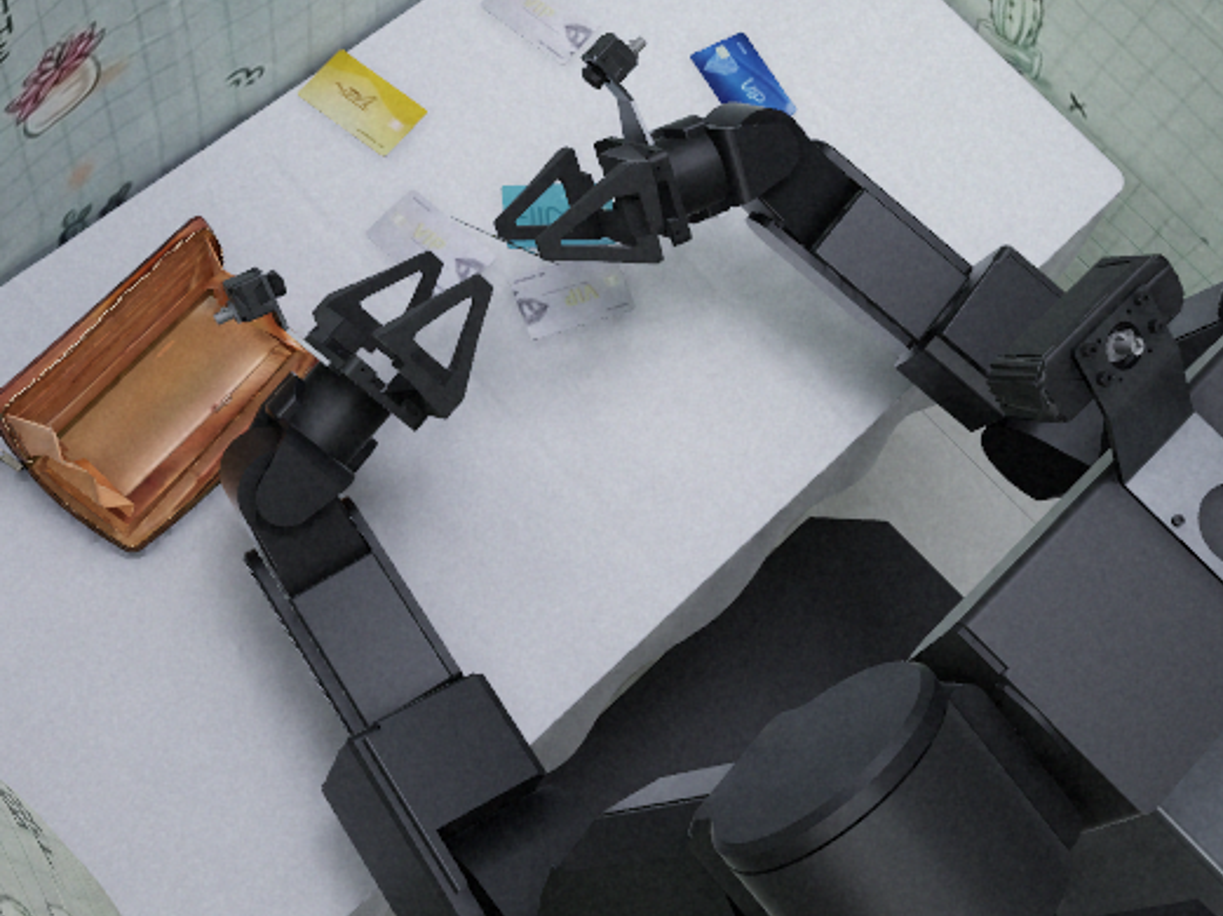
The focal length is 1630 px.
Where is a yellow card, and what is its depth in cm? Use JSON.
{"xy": [360, 88], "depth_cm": 127.8}
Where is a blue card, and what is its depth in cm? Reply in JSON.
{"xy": [735, 83], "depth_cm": 134.4}
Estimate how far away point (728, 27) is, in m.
1.365
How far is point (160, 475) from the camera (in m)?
1.121
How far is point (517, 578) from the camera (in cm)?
116.9
